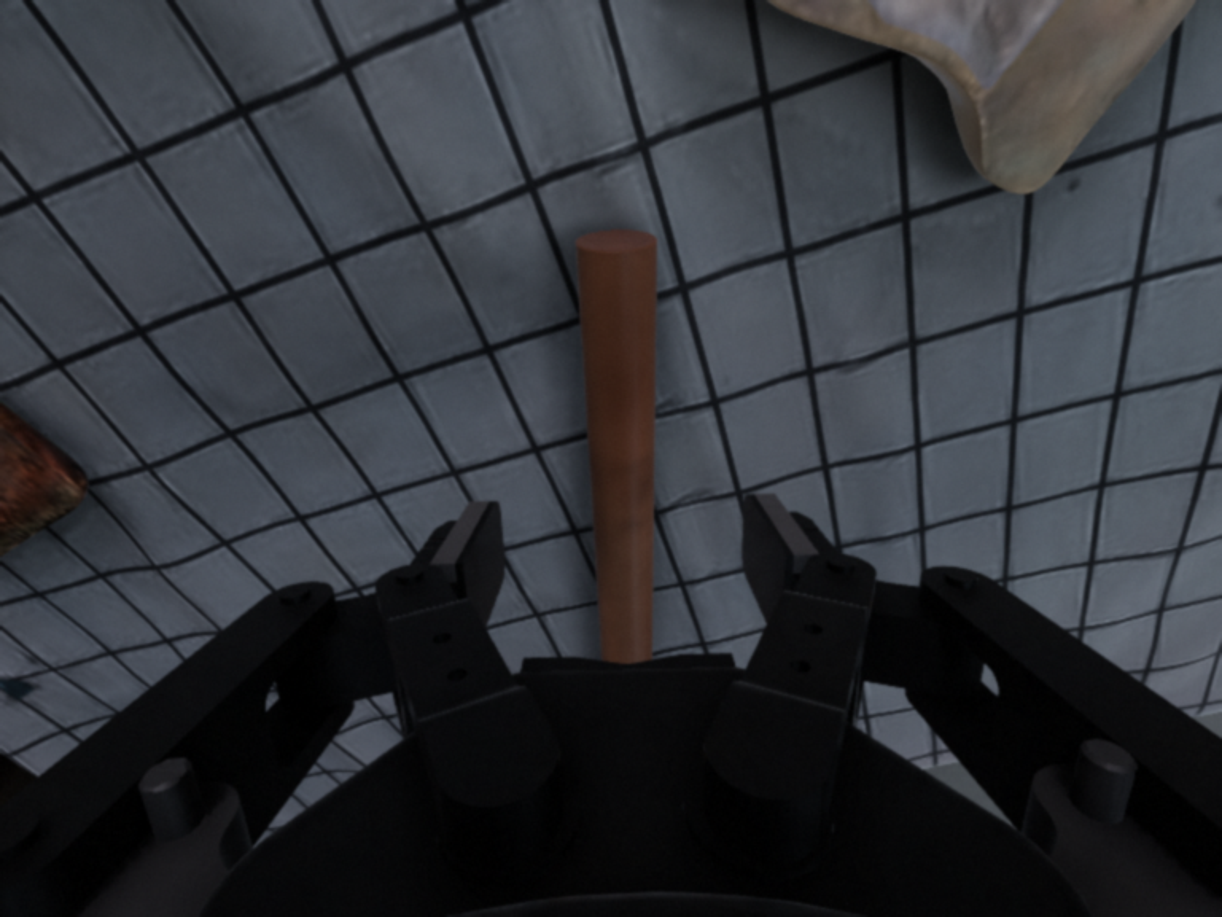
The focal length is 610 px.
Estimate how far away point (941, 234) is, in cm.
20.5
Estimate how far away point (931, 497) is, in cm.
26.8
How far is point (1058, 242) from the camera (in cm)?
20.6
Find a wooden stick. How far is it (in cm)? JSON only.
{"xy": [610, 319], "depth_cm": 19.3}
